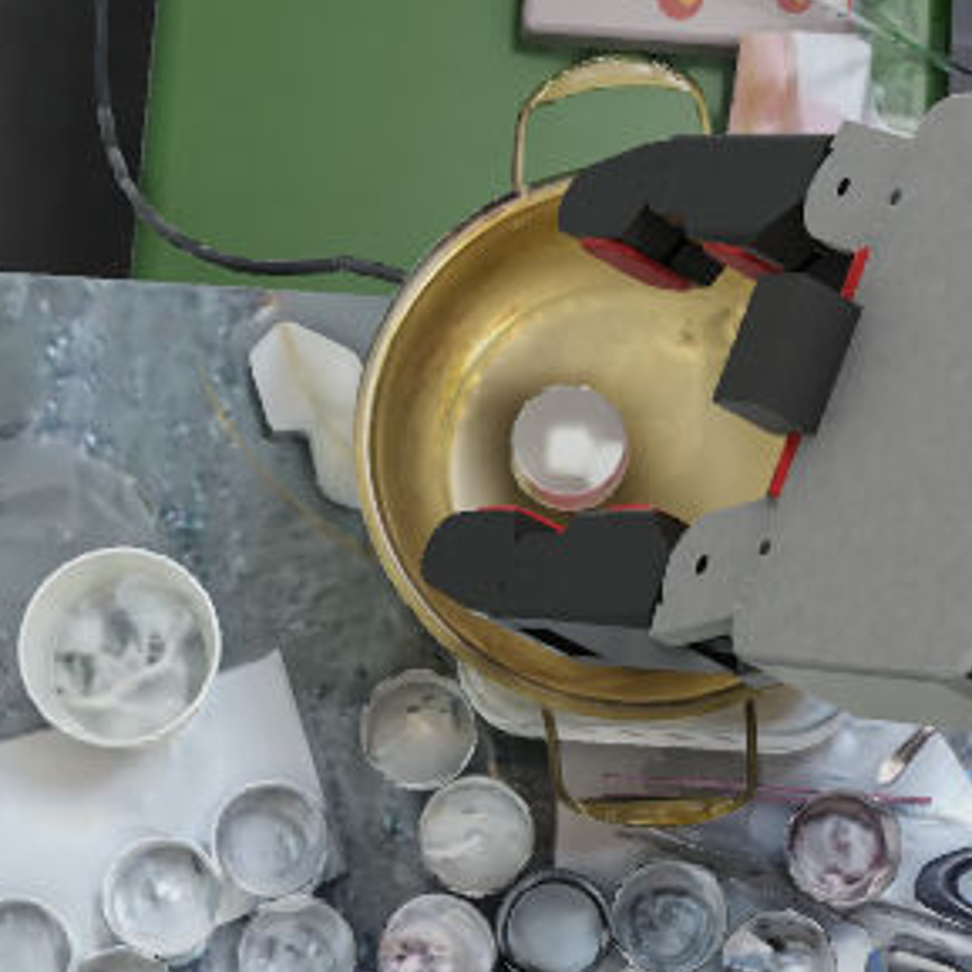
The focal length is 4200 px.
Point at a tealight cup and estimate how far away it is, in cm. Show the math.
Pixel: (428, 718)
Edge pixels: (377, 686), (460, 769)
Size in the image = sqrt((460 - 377)^2 + (769 - 686)^2) = 117 px
Real size: about 4.2 cm
Distance = focal length * real size / size in the image = 4200 * 4.2 / 117 = 150.8 cm
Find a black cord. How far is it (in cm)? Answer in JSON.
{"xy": [297, 264], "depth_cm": 155.7}
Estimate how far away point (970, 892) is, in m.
1.50
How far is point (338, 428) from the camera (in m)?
1.52
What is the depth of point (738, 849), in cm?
149.7
